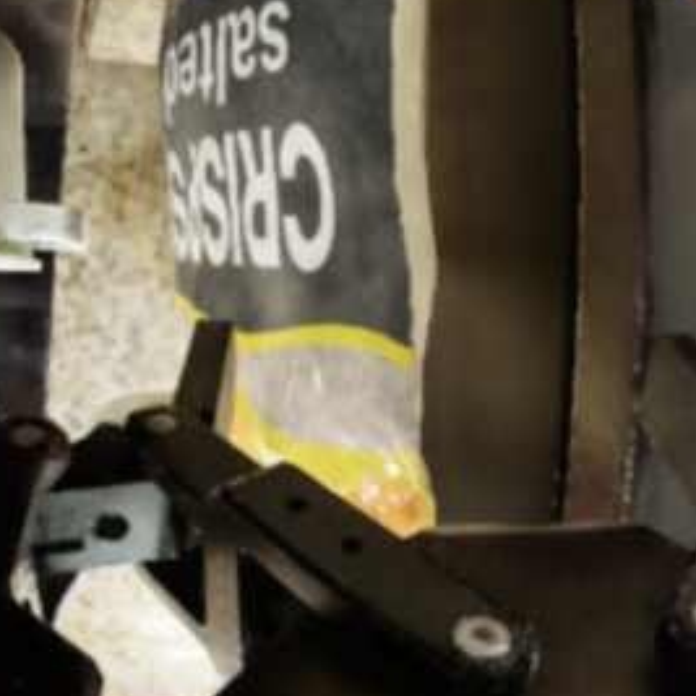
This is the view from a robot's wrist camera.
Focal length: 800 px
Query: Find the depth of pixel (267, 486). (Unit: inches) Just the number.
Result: 4
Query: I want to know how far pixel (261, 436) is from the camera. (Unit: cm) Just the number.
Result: 26
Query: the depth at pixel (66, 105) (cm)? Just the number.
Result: 50
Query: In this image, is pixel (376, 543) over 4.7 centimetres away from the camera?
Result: yes
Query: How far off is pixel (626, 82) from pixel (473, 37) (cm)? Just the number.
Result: 10
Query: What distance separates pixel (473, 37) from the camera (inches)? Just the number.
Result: 11
